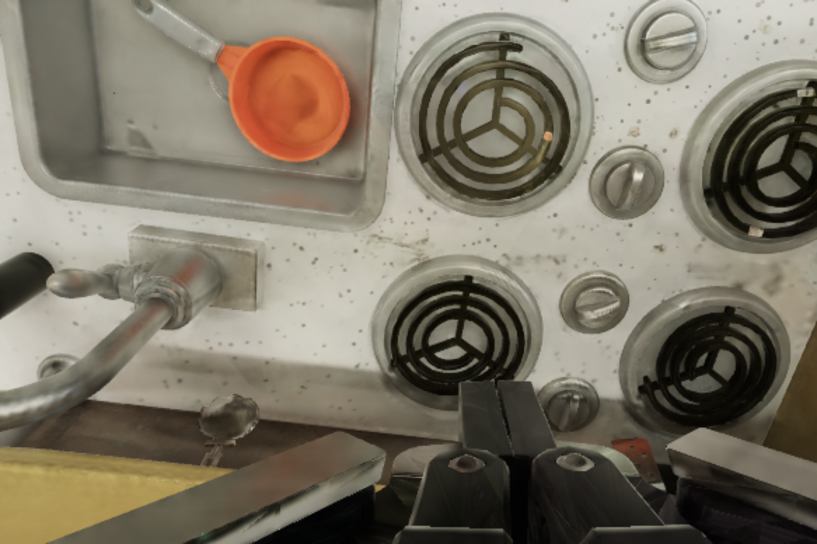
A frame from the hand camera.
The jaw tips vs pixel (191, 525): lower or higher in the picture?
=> higher
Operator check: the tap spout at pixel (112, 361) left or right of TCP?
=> left
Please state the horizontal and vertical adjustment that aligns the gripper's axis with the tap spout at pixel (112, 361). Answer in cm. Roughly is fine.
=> left by 19 centimetres; down by 4 centimetres
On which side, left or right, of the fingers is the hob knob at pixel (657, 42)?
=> right
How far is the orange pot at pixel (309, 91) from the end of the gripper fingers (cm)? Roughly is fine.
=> ~39 centimetres
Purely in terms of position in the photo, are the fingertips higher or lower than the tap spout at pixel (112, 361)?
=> lower
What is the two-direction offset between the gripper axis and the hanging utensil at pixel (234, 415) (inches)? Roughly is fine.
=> left by 6 inches; down by 4 inches
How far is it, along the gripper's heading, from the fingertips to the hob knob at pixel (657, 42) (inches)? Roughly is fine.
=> ~10 inches
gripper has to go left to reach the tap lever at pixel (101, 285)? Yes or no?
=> yes
